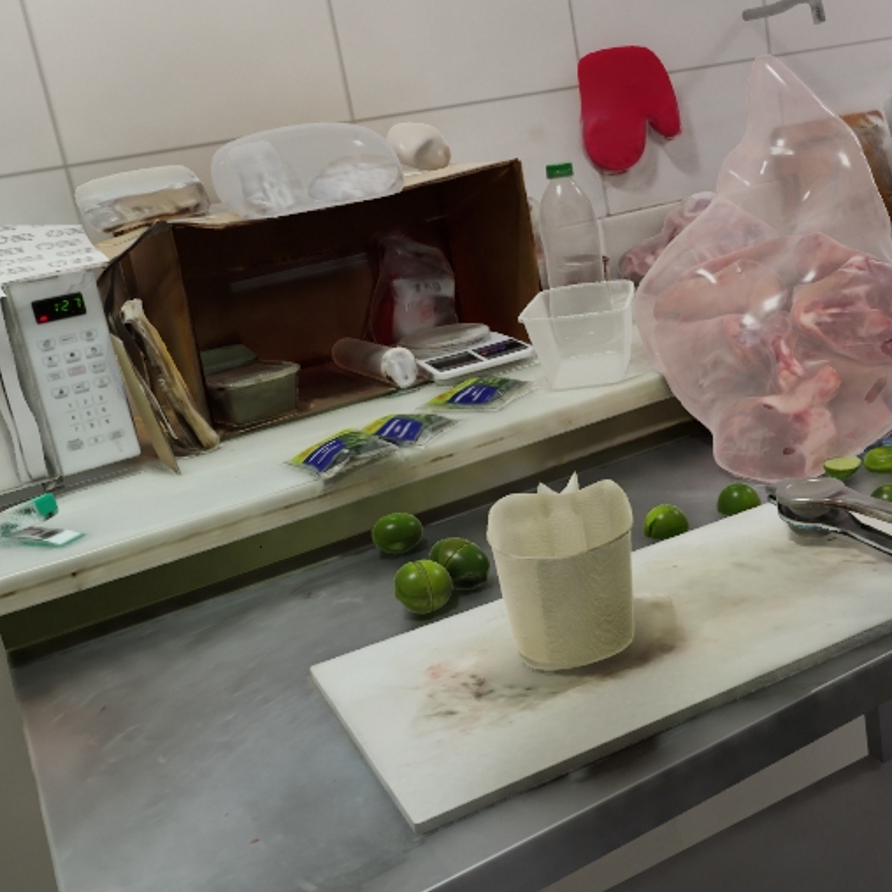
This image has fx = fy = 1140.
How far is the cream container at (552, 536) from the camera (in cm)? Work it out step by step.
Real size ~ 15.9 cm
Edges: (550, 490), (595, 661)
Apparent size = sqrt((595 - 550)**2 + (661 - 490)**2) = 177 px
Distance from the camera = focal length * real size / apparent size = 1140 * 15.9 / 177 = 102.4 cm
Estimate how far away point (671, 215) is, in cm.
208.0
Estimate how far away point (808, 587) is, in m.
1.027
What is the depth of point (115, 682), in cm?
108.1
